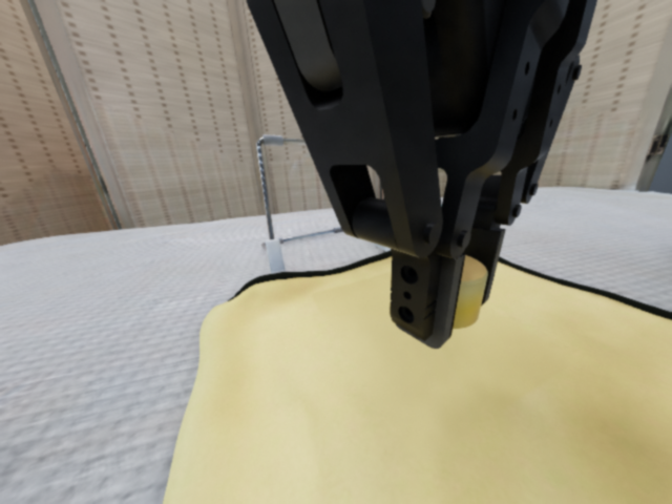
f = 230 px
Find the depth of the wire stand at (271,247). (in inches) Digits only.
8.7
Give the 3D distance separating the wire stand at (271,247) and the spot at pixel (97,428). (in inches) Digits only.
6.0
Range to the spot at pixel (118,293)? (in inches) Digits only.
9.3
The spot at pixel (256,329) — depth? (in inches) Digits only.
6.3
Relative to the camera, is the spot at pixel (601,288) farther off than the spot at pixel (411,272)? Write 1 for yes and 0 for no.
1
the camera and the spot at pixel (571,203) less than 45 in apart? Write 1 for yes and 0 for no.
1
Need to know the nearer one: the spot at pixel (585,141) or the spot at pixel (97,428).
spot at pixel (97,428)
